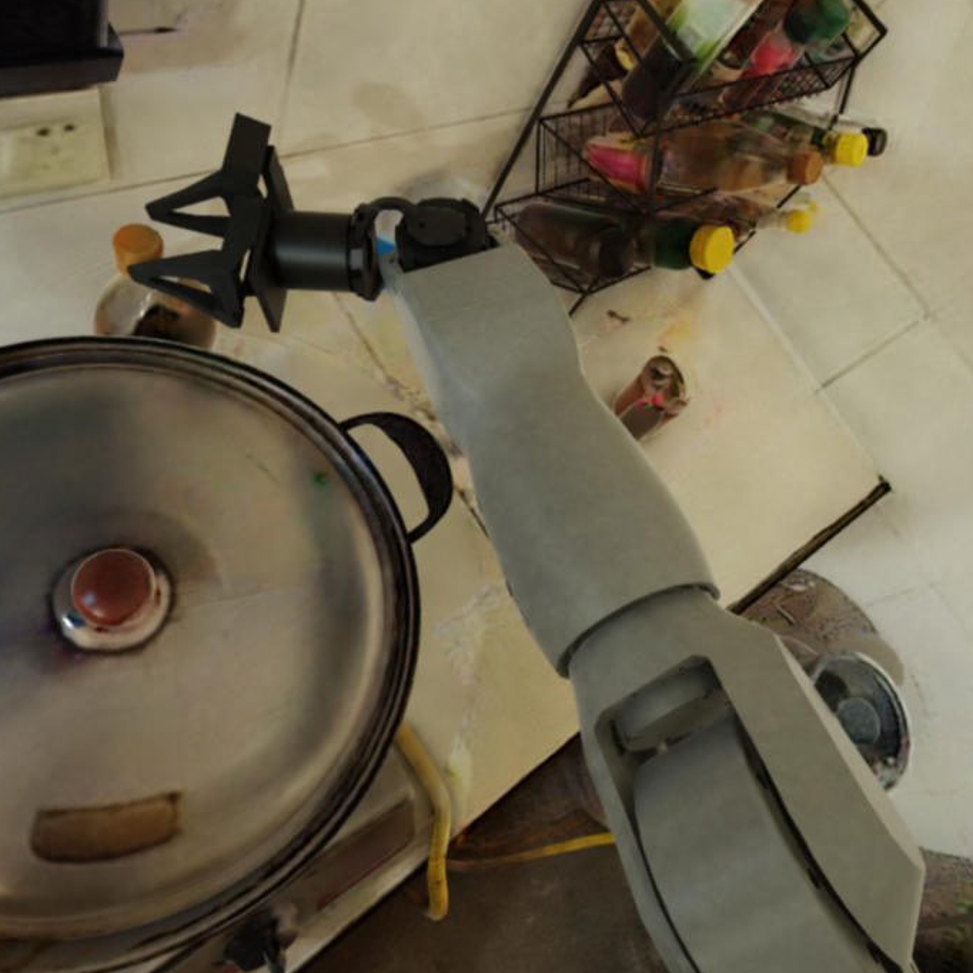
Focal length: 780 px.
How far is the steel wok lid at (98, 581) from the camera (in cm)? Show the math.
Actual span ≈ 32.8 cm
Endpoints: (98, 352), (98, 935)
Span in the image = 935 - 352 = 583 px
Depth = focal length × actual span / span in the image = 780 × 32.8 / 583 = 43.9 cm
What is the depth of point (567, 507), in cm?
39.3
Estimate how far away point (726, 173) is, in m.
0.824
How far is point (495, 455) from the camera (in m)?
0.431
